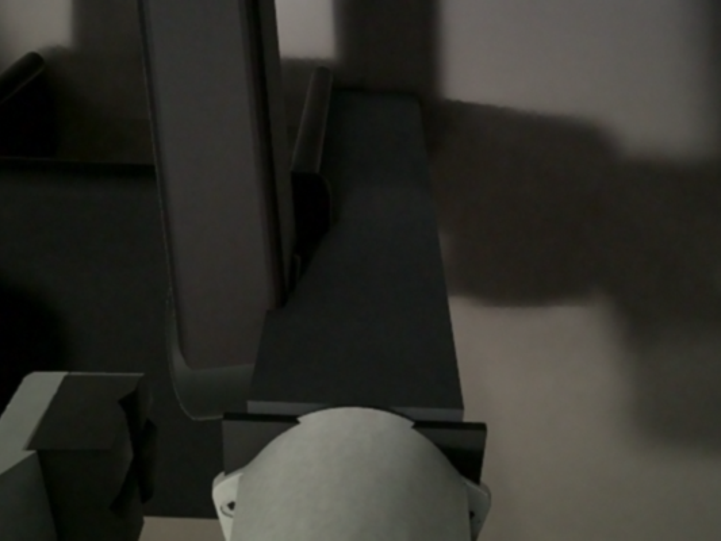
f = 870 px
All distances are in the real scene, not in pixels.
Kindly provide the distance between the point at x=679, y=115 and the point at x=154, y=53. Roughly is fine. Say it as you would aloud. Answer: Eighty-three centimetres.
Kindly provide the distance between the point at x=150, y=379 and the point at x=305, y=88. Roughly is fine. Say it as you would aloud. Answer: Forty-nine centimetres.
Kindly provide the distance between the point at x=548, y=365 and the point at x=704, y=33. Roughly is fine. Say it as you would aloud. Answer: Fifty-four centimetres.
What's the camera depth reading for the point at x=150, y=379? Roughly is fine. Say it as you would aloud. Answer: Eighty-five centimetres.
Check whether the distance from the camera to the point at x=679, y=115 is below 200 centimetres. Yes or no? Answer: Yes.
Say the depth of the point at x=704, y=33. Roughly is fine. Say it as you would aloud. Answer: One hundred thirteen centimetres.
